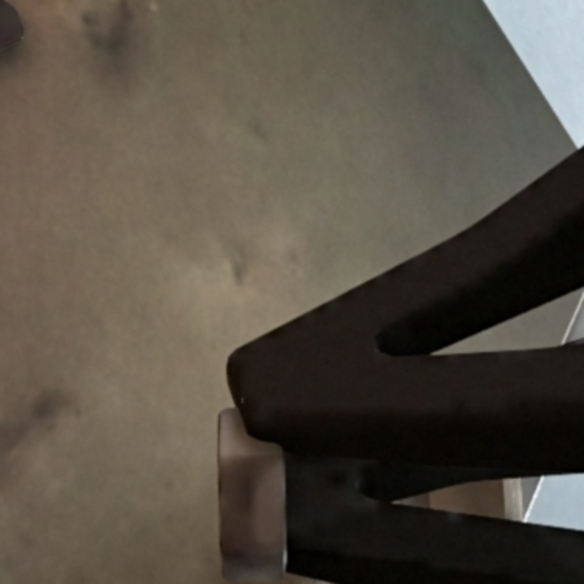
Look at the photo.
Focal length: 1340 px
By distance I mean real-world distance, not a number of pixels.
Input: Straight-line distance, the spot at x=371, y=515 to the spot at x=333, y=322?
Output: 2.2 cm
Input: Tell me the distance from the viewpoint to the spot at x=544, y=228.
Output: 14.9 cm
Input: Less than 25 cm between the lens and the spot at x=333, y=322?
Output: yes
